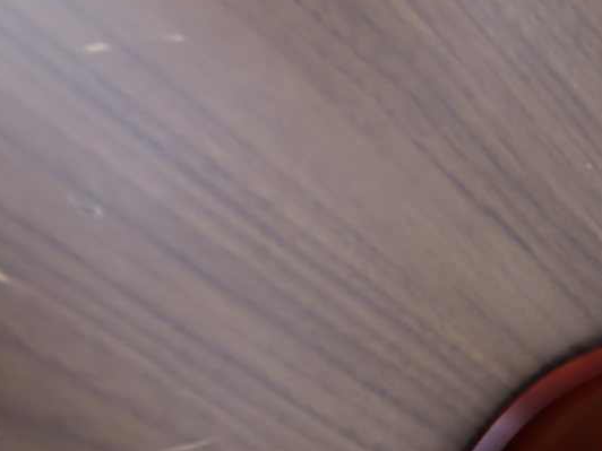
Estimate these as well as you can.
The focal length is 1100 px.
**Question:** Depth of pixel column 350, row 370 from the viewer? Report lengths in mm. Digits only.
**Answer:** 287

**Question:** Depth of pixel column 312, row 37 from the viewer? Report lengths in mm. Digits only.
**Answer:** 267

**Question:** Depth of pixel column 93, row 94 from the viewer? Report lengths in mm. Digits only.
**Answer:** 244

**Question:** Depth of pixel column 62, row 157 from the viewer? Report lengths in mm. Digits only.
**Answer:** 243

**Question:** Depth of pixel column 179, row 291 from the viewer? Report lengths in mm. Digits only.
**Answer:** 261

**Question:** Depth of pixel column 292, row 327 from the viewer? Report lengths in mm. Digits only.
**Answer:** 277

